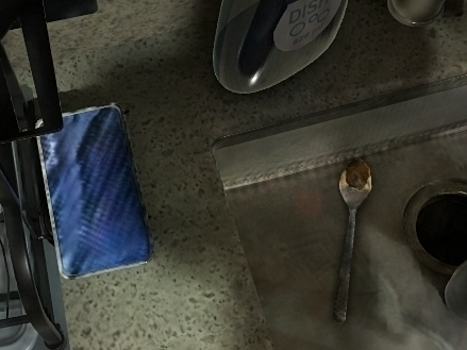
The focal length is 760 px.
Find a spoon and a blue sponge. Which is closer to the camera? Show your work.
Spoon: pixel (354, 177), depth ≈ 86.1 cm
Blue sponge: pixel (92, 239), depth ≈ 61.9 cm
Depths: 61.9 < 86.1
Closer: blue sponge
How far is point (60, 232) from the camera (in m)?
0.62
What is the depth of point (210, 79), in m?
0.75
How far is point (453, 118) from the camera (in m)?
0.86
